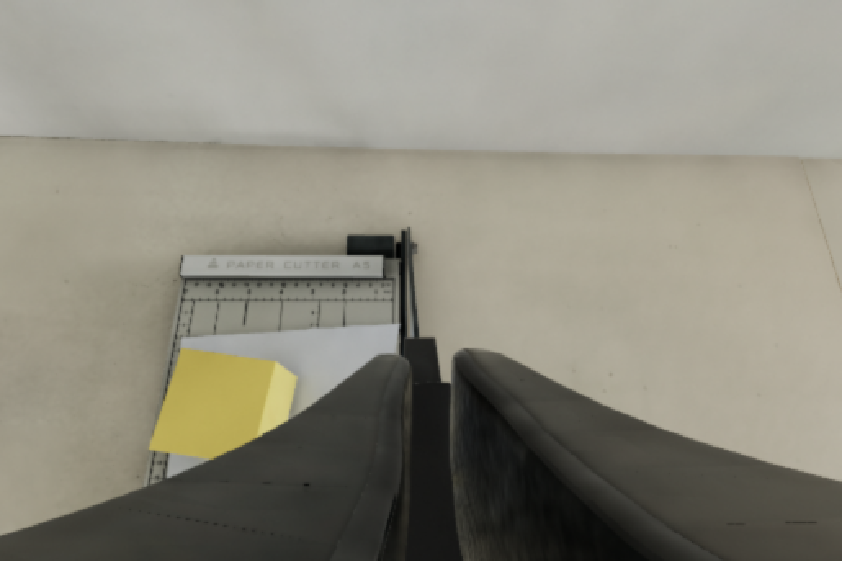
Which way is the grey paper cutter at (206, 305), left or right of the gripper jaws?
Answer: left
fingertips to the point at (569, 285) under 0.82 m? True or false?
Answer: true
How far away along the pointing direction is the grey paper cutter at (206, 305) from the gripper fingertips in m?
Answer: 0.260 m
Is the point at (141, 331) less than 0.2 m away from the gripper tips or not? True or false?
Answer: false
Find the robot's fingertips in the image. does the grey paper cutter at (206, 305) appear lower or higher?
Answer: higher
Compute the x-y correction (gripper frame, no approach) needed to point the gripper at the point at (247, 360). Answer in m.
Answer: 0.103 m to the left, then 0.064 m down
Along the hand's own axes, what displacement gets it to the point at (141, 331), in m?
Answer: 0.232 m to the left, then 0.079 m down, then 0.282 m forward
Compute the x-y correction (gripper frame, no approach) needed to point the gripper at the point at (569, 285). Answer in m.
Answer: 0.141 m to the right, then 0.045 m down
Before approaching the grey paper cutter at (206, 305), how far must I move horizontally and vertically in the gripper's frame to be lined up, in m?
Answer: 0.164 m to the left, then 0.050 m down
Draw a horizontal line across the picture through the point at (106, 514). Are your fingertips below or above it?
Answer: above
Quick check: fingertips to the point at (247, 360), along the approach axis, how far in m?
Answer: 0.179 m
